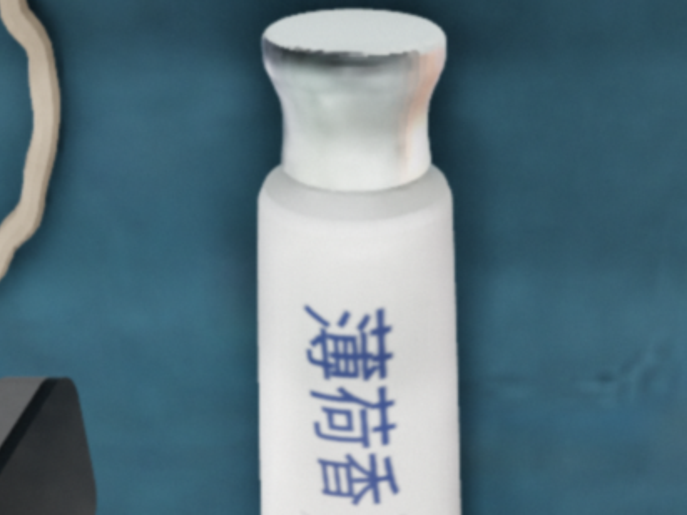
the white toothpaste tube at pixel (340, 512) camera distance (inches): 7.0
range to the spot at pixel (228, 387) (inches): 7.8
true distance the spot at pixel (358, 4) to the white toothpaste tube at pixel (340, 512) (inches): 3.9
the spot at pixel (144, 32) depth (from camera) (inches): 6.5
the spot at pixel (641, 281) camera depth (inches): 7.1
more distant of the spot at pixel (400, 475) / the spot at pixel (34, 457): spot at pixel (400, 475)
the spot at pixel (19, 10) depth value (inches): 6.3
